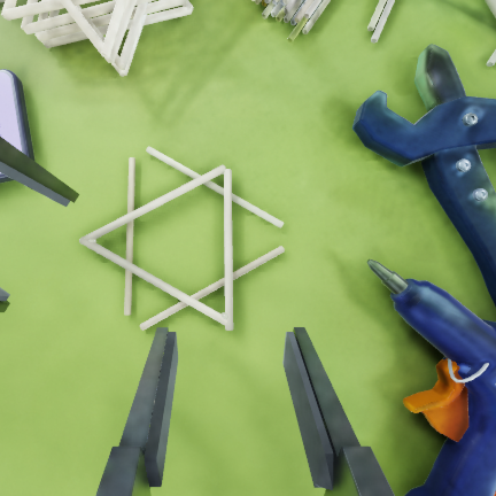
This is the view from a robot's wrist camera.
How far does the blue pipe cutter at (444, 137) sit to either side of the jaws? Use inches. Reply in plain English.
Centering the tool tip on the blue pipe cutter at (444, 137) calls for a sideways translation of 5 in to the right.
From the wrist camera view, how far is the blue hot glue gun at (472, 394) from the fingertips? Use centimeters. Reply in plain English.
From the fingertips, the distance to the blue hot glue gun at (472, 394) comes to 15 cm.
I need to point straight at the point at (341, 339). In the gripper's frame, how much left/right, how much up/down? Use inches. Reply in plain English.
In the gripper's frame, pointing the fingers straight at the point at (341, 339) calls for a shift of 3 in to the right and 2 in down.
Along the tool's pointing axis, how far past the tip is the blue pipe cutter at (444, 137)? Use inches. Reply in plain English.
The axial distance from the jaws to the blue pipe cutter at (444, 137) is 4 in.
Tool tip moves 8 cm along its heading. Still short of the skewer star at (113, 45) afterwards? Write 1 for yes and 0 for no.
1
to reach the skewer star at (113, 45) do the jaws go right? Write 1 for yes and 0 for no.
0
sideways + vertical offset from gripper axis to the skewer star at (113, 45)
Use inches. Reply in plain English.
To center the skewer star at (113, 45) on the tool axis, the gripper moves 2 in to the left and 4 in up.
